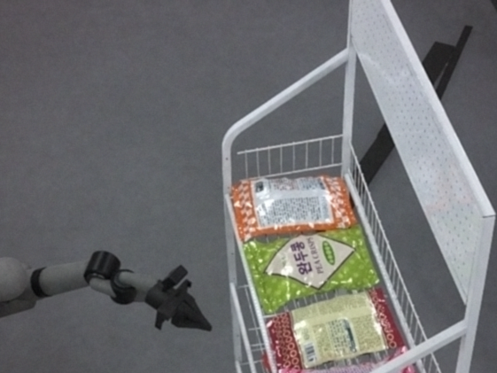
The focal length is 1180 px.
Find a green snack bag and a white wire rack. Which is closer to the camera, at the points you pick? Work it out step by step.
Green snack bag: at (328, 268), depth ≈ 215.2 cm
White wire rack: at (449, 141), depth ≈ 165.1 cm
Comparison: 165.1 < 215.2
Answer: white wire rack
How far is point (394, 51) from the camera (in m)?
1.866
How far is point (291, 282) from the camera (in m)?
2.141
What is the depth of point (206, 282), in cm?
335.8
